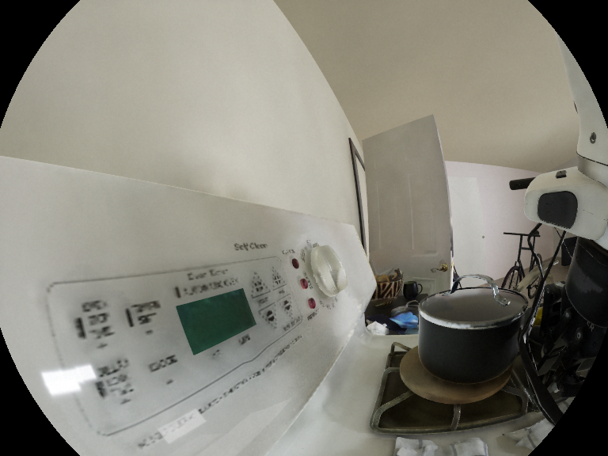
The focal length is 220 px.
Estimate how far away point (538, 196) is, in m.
0.082
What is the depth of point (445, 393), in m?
0.171
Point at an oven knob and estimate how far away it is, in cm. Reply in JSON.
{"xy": [330, 283], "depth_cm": 19.8}
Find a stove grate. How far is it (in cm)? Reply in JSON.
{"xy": [457, 410], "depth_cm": 14.3}
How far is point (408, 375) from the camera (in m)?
0.232
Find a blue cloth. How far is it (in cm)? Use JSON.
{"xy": [405, 318], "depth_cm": 88.0}
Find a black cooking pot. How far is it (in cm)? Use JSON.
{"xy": [500, 343], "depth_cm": 15.0}
